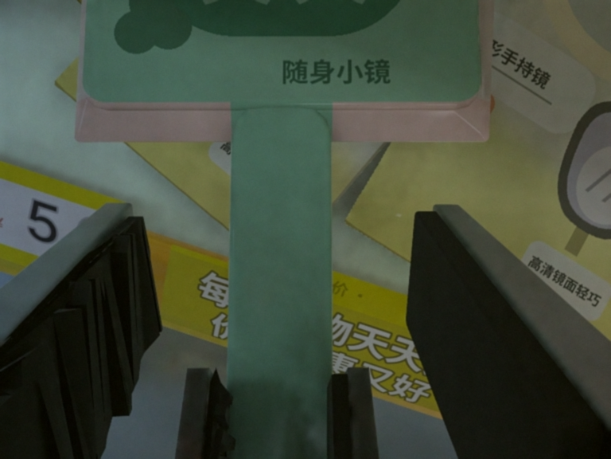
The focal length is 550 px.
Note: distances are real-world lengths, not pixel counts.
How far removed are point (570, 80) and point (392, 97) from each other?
0.109m

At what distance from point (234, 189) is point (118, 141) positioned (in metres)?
0.029

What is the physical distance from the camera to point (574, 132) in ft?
0.634

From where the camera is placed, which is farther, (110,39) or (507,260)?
(110,39)

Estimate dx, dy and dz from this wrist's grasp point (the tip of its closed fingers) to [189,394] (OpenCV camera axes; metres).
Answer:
(-0.017, 0.023, 0.013)

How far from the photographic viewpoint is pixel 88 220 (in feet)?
0.240

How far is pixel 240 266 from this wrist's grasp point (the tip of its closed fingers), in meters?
0.033

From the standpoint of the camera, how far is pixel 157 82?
0.120 m

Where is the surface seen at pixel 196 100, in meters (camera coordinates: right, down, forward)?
(-0.024, -0.028, 0.119)

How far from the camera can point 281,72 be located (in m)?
0.120

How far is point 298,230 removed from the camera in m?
0.116

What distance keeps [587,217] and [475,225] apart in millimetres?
141

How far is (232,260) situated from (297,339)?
2.1cm

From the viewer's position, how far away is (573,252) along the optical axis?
0.626 feet

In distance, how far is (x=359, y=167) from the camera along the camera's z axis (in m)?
0.194

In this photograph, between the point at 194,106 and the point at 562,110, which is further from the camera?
the point at 562,110

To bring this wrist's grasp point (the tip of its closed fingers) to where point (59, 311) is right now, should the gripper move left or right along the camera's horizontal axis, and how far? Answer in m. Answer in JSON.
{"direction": "left", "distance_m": 0.019}

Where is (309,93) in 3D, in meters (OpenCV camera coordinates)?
(0.001, -0.030, 0.119)

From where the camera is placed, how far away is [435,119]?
4.73 inches

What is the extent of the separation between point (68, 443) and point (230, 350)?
63mm

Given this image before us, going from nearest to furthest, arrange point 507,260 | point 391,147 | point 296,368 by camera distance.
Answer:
point 507,260 < point 296,368 < point 391,147

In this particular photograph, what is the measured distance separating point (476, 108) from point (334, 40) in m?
0.035

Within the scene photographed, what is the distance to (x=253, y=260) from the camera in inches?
4.53

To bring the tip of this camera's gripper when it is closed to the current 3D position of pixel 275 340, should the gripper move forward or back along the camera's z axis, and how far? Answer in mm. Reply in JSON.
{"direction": "forward", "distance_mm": 29}

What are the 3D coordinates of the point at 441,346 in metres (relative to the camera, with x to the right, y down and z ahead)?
(0.016, 0.014, 0.066)

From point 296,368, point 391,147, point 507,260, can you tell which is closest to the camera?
point 507,260

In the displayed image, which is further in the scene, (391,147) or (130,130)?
(391,147)
